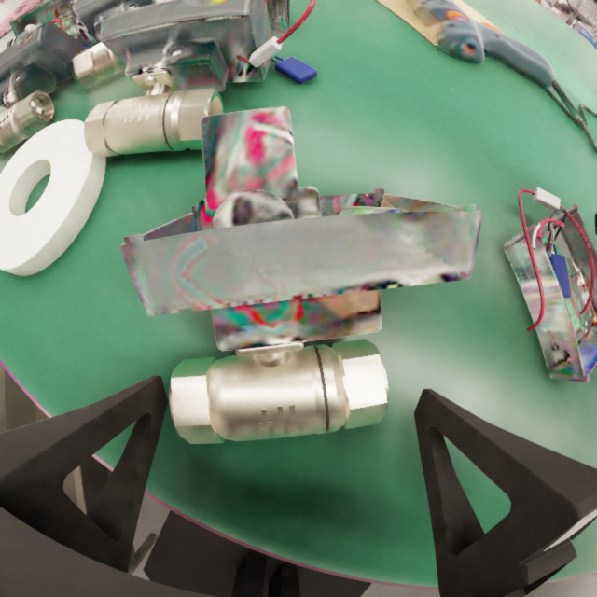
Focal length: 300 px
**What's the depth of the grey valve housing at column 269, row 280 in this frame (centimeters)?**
~6.7cm

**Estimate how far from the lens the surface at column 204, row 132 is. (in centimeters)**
~7.4cm

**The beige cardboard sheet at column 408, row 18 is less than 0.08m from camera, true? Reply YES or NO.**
NO

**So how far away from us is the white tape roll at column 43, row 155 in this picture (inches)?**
~5.2in

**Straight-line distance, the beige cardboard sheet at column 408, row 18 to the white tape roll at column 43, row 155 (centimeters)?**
~34.8cm

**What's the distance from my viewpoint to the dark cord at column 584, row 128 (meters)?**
~0.176m

